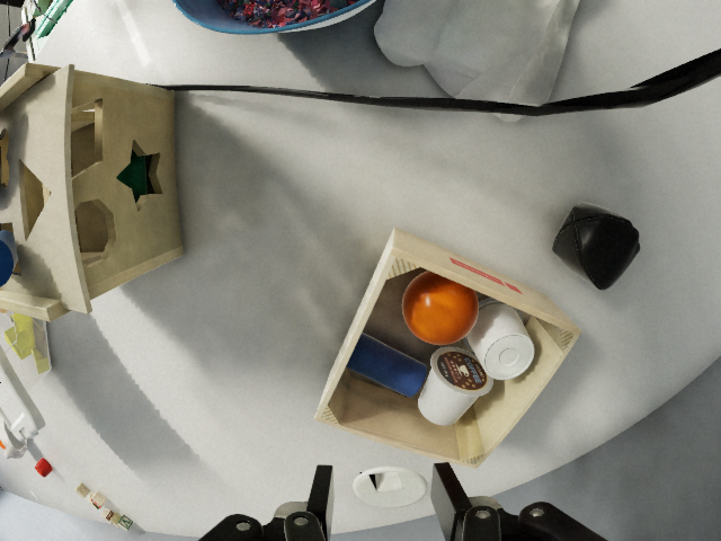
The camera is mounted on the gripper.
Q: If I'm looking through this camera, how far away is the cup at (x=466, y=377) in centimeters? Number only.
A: 21.4
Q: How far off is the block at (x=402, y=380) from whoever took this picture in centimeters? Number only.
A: 22.5
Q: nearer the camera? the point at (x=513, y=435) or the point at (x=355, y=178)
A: point at (x=355, y=178)
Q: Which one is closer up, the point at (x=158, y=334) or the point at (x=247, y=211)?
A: point at (x=247, y=211)
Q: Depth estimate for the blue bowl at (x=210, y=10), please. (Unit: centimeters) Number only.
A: 15.1
